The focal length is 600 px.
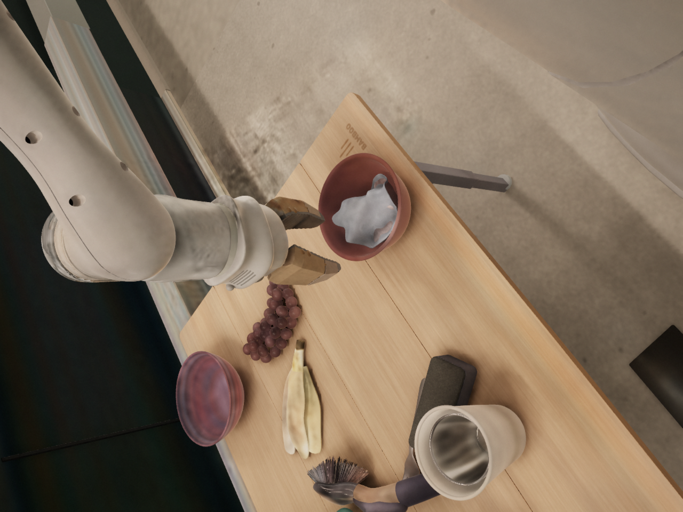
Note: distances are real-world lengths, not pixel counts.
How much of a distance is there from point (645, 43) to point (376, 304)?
517 millimetres

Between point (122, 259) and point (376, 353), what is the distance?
0.43m

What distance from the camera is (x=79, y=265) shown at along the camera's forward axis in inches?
19.76

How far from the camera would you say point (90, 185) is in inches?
18.23

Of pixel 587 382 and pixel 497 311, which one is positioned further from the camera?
pixel 497 311

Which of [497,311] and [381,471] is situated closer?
[497,311]

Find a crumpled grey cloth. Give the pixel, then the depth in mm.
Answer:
(368, 226), 772 mm

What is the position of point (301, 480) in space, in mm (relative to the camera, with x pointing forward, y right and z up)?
(913, -61, -343)

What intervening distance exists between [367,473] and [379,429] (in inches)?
2.38

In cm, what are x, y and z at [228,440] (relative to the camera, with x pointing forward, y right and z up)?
(103.7, -19.5, -32.0)

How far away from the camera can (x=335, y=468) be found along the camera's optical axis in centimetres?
80.9

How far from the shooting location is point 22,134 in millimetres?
443

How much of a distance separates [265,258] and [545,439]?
1.204 ft

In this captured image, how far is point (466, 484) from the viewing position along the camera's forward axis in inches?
24.16

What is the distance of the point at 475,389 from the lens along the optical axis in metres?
0.72

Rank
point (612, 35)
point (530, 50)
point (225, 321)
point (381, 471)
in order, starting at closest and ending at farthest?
point (612, 35)
point (530, 50)
point (381, 471)
point (225, 321)

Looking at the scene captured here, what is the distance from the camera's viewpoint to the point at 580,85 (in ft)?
1.49

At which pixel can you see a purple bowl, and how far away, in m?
[214,417], 1.039 m

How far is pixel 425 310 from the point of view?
77.6cm
